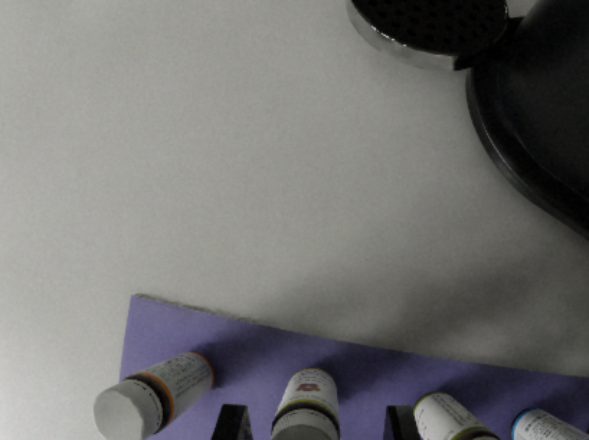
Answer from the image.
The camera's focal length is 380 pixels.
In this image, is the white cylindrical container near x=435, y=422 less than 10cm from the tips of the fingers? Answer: yes
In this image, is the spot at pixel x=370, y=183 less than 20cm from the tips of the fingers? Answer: yes
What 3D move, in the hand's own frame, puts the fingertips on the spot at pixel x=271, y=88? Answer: left: 2.8cm, up: 11.0cm, forward: 12.6cm
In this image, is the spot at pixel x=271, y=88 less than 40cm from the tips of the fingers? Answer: yes
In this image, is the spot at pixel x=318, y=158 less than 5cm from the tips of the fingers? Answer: no
